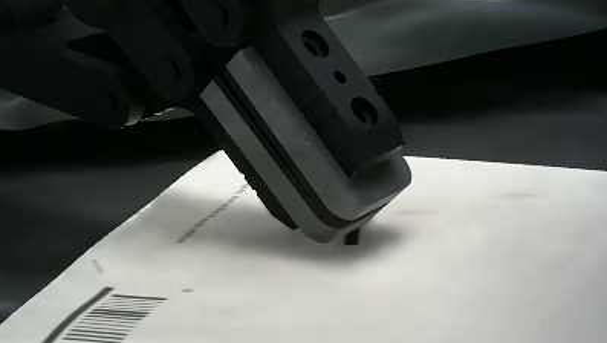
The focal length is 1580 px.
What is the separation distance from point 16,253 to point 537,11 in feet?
0.56

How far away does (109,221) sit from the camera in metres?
0.35

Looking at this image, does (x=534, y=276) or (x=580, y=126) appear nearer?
(x=534, y=276)

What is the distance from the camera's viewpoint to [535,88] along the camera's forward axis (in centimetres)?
45.5

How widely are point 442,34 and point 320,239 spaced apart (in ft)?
0.46

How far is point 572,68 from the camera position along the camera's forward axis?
47.3cm

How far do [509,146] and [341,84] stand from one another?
0.11 meters

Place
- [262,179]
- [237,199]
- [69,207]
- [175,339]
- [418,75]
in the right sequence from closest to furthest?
[175,339]
[262,179]
[237,199]
[69,207]
[418,75]

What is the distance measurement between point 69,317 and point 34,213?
0.10 metres

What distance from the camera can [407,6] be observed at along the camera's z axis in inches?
17.69

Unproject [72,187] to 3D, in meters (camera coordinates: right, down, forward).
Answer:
(-0.055, 0.004, 0.375)

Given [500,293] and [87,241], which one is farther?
[87,241]

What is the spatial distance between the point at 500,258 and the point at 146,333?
71mm

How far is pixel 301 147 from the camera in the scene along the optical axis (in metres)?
0.29

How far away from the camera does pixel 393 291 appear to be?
279 mm

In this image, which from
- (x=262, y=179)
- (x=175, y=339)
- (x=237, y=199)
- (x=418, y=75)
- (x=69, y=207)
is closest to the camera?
(x=175, y=339)

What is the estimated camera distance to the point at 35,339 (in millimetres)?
260

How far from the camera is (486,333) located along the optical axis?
0.26m

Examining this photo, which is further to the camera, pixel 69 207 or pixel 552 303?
pixel 69 207

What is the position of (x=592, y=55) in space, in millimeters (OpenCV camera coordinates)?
(87, -35, 478)

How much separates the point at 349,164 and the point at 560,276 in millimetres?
43

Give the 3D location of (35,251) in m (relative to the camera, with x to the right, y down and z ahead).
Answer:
(-0.057, 0.017, 0.337)

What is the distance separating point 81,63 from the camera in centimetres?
31.9
